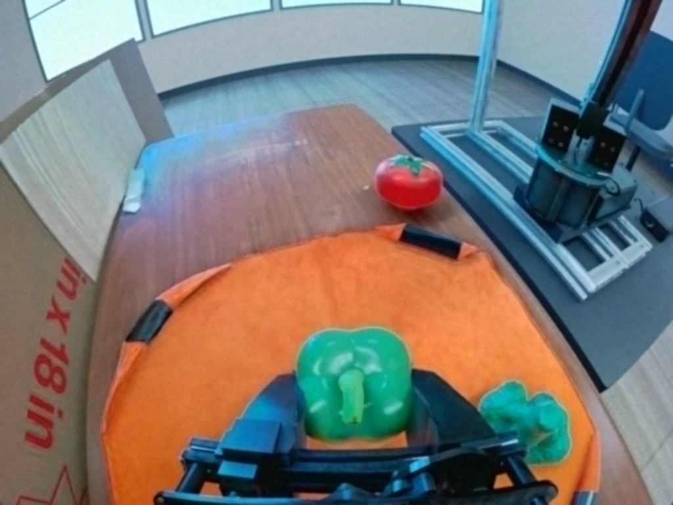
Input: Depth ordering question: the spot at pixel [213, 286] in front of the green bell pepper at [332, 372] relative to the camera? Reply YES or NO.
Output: NO
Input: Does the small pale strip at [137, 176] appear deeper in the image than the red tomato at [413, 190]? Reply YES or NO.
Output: YES
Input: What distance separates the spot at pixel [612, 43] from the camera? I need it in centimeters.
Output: 13.8 centimeters
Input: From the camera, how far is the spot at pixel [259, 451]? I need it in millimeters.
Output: 65 millimeters
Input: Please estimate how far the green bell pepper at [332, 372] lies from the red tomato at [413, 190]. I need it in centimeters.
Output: 17.9 centimeters
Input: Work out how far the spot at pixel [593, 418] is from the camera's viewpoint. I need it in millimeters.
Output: 143 millimeters
